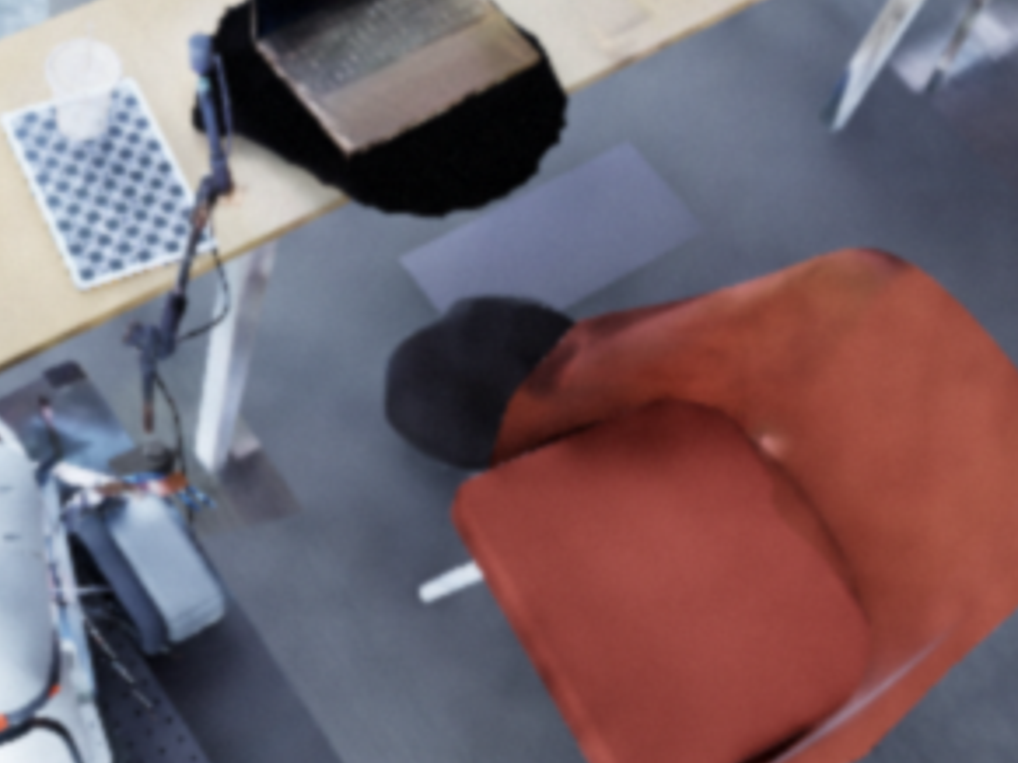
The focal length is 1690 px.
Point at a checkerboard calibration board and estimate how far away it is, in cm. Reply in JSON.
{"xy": [127, 215], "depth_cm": 223.8}
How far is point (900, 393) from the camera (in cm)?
229.5
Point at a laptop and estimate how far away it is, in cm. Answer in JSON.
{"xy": [358, 36], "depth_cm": 238.4}
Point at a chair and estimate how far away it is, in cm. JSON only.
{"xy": [865, 474], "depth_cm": 236.0}
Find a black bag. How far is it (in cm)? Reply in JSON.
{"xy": [533, 110], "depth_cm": 237.0}
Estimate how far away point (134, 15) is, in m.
2.426
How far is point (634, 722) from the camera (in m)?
2.258
